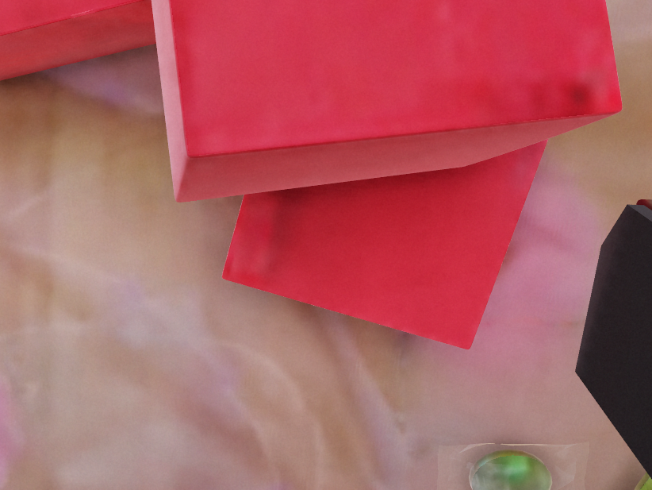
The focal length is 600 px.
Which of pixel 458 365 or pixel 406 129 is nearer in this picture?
pixel 406 129

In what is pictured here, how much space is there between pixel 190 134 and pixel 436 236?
0.085 meters

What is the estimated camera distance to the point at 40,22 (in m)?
0.132

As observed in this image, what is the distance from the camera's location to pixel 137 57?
0.611 ft

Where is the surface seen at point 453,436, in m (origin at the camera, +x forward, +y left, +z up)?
(0.215, -0.044, -0.067)

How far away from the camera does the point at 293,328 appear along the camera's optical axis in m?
0.205

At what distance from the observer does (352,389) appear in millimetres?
210

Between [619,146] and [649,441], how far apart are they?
15.0 centimetres

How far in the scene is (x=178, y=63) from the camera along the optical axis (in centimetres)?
8.1

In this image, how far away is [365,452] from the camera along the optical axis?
0.215 m

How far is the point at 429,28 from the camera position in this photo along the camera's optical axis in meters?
0.090

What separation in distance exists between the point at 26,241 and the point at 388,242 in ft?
0.409

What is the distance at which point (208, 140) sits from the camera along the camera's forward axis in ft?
0.264

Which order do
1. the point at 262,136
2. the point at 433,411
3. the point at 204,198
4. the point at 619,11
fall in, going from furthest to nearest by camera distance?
the point at 433,411 → the point at 619,11 → the point at 204,198 → the point at 262,136

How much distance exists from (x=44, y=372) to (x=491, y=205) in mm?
160

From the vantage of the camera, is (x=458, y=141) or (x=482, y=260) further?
(x=482, y=260)

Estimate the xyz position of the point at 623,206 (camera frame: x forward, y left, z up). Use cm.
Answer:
(20.0, -9.5, 1.2)

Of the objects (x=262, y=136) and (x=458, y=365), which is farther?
(x=458, y=365)

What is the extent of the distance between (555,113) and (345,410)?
14.4 cm

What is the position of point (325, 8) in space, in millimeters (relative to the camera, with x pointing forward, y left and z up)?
(86, 0, 34)

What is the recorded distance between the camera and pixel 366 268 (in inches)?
6.01

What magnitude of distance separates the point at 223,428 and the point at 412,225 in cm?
10.9

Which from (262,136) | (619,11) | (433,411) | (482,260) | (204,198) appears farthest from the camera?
(433,411)
